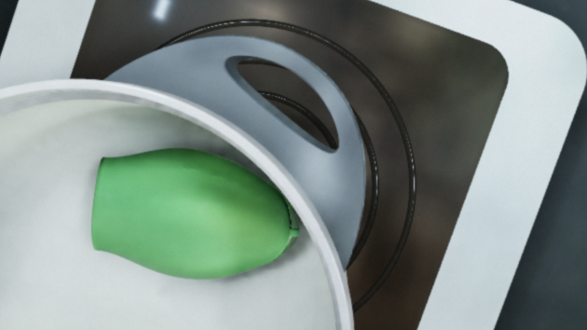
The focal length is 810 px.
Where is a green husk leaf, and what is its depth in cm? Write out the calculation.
Location: (181, 205)
Opposite edges: (93, 200), (299, 229)
Span in pixels = √((299 − 93)² + (229 − 200)²) = 208 px
Actual span ≈ 5.5 cm
Distance = focal length × actual span ÷ span in pixels = 810 × 5.5 ÷ 208 = 21.4 cm
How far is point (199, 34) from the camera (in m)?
0.221
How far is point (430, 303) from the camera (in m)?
0.226
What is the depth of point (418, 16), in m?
0.221
